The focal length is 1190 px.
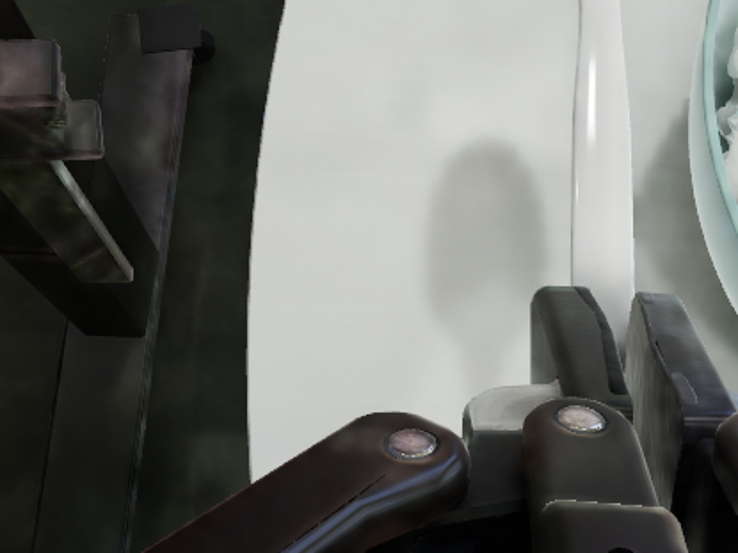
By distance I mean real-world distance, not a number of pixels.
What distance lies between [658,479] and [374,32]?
0.186 meters

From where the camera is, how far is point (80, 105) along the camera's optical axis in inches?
11.39

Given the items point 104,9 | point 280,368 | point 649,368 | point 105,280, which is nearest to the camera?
point 649,368

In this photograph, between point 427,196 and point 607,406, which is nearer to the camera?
point 607,406

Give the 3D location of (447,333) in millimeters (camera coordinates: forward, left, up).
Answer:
(285, -19, -14)

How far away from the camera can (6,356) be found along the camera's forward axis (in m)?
1.035

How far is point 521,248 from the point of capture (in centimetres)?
29.1

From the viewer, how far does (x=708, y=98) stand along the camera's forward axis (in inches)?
8.97

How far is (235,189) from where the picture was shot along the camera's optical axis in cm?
107.7

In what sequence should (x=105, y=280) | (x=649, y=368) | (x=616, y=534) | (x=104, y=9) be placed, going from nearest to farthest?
(x=616, y=534), (x=649, y=368), (x=105, y=280), (x=104, y=9)

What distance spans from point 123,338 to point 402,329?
72.6 centimetres

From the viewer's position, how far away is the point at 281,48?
0.304 m

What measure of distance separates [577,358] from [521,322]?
0.474ft

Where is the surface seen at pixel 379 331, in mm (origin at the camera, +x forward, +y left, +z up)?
(285, -3, -13)

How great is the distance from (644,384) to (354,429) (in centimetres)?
5.0

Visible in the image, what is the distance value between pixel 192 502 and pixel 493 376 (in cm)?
76.3

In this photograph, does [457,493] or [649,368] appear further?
[649,368]

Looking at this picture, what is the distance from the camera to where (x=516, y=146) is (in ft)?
0.977

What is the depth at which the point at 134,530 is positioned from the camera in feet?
3.281

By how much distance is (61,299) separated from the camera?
2.787ft

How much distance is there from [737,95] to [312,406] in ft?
0.405

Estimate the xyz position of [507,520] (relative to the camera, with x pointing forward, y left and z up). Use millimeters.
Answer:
(119, -14, -24)

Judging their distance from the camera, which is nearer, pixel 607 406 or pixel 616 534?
pixel 616 534
